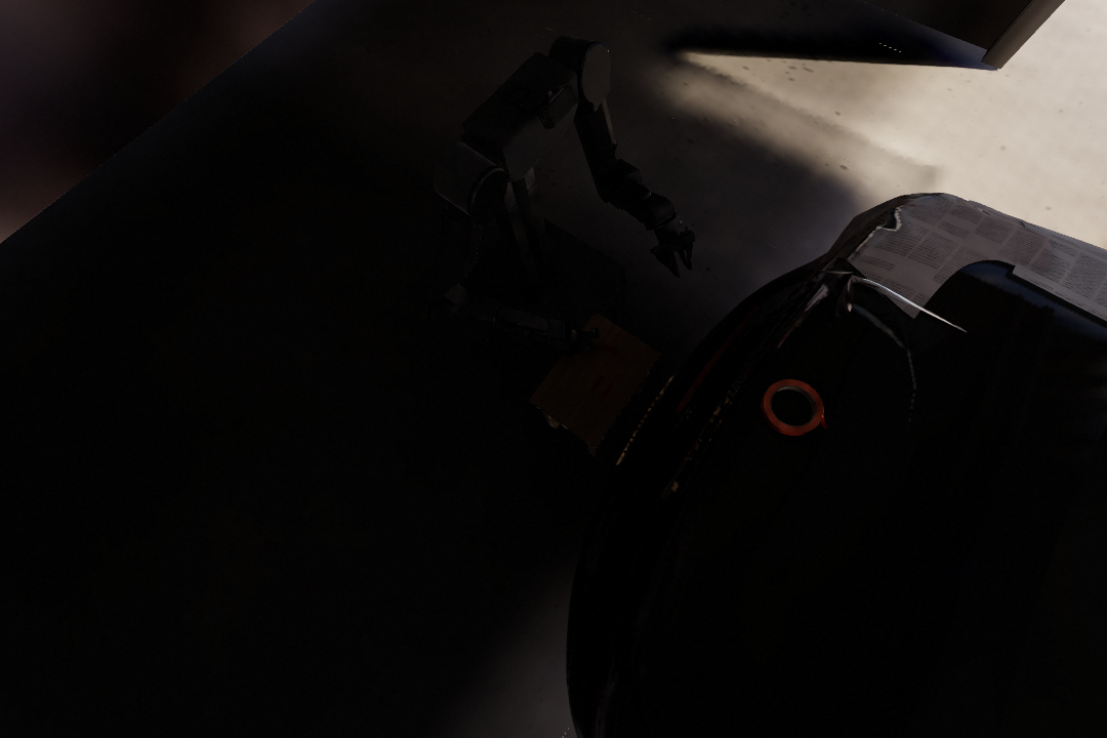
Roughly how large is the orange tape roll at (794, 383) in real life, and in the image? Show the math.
Actual size ≈ 10.5 cm
Edge pixels: (762, 414), (821, 400)
Size in the image = sqrt((821 - 762)^2 + (414 - 400)^2) = 61 px
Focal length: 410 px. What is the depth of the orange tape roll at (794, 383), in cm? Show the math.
Distance from the camera = focal length * actual size / size in the image = 410 * 10.5 / 61 = 70.6 cm
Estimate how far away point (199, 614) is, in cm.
164.9
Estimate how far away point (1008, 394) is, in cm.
73.2
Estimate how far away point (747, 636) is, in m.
0.629
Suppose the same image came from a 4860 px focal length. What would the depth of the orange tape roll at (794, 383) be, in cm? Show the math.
Distance from the camera = focal length * actual size / size in the image = 4860 * 10.5 / 61 = 836.6 cm
